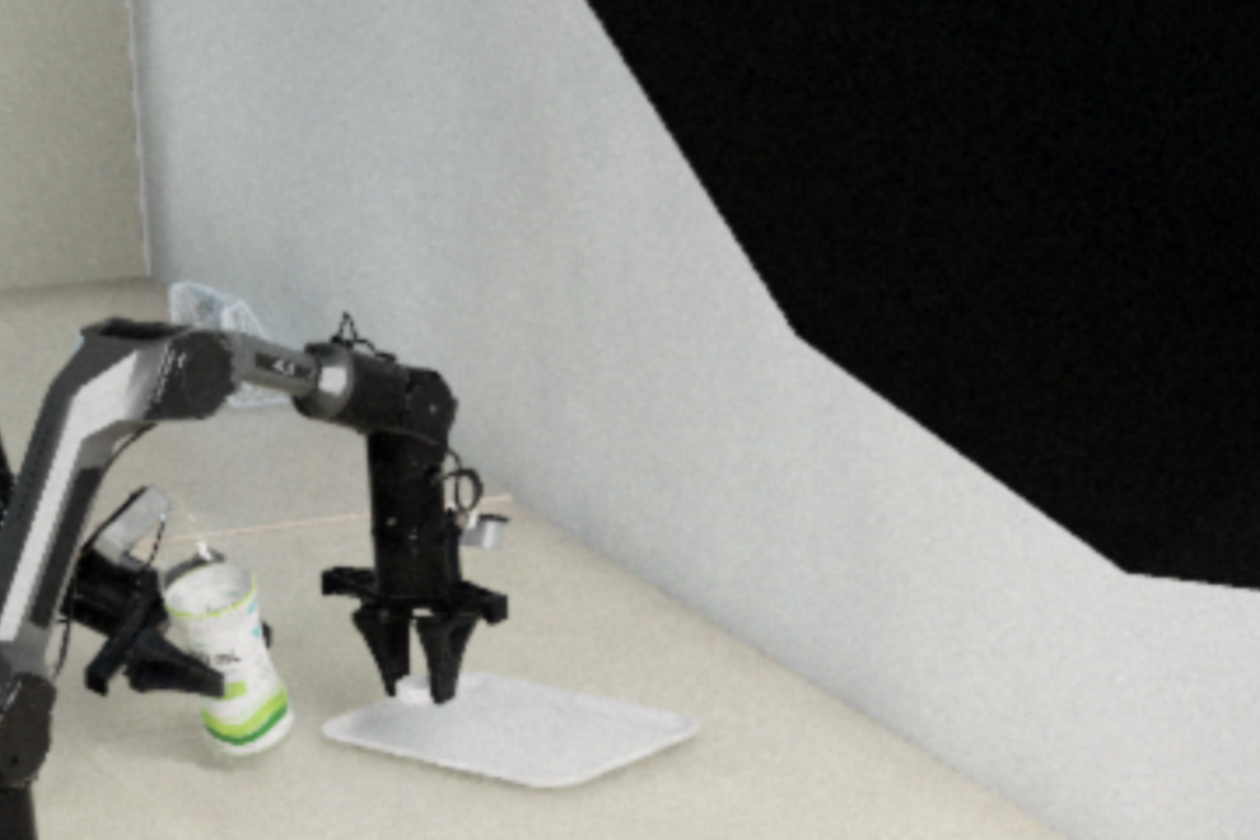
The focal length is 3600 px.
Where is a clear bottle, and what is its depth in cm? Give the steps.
Position in the image: (229, 624)
Edge pixels: (178, 490), (260, 759)
Size in the image = sqrt((260 - 178)**2 + (759 - 490)**2) = 281 px
Actual size ~ 22.3 cm
Depth = focal length * actual size / size in the image = 3600 * 22.3 / 281 = 285.7 cm
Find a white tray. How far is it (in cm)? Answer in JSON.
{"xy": [491, 733], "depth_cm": 287.3}
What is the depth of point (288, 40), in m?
4.077
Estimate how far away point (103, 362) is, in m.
2.438
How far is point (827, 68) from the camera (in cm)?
118.4
